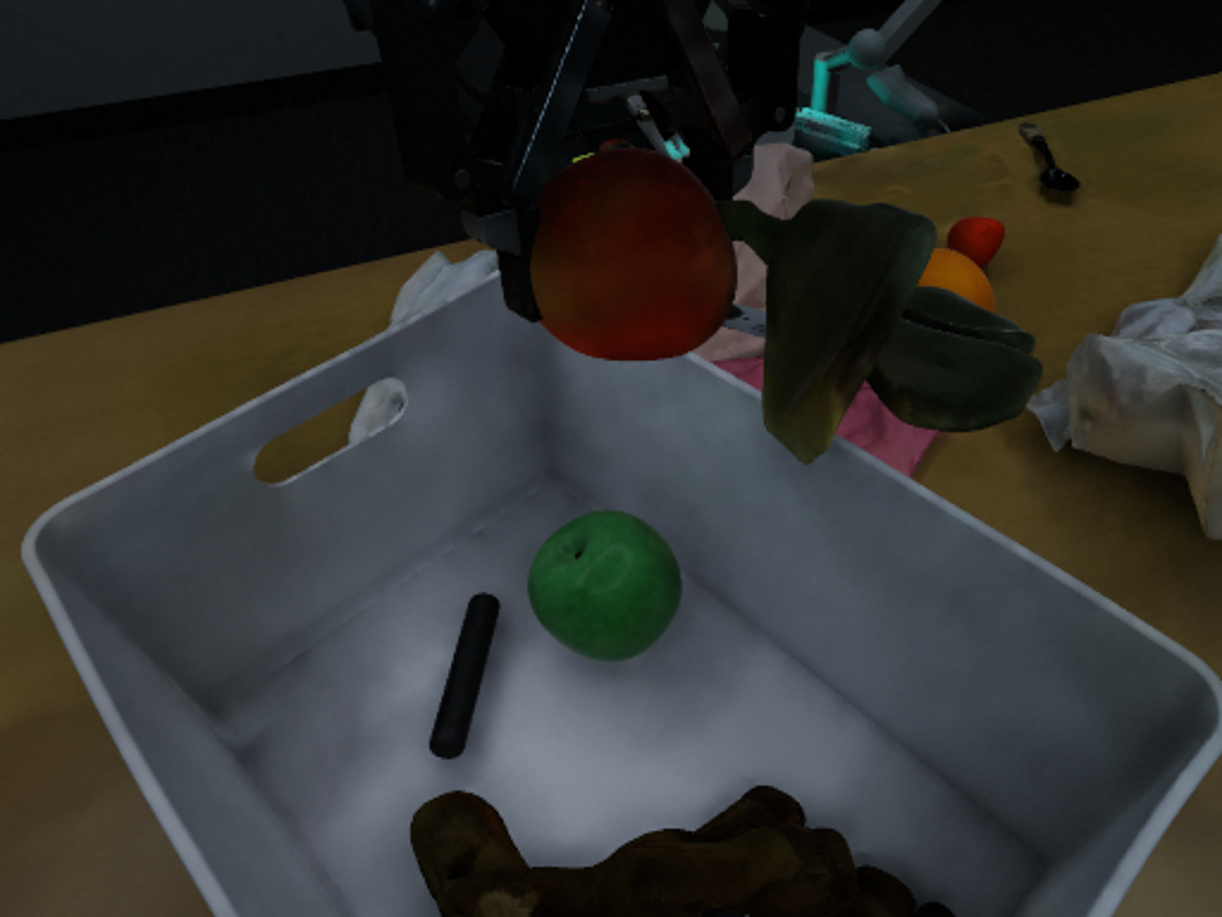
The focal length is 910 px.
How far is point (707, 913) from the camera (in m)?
0.38
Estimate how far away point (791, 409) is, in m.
0.24
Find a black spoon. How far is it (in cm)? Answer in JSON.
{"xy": [1060, 182], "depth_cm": 83.3}
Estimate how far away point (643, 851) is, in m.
0.37
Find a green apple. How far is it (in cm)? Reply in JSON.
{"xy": [638, 583], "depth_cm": 44.6}
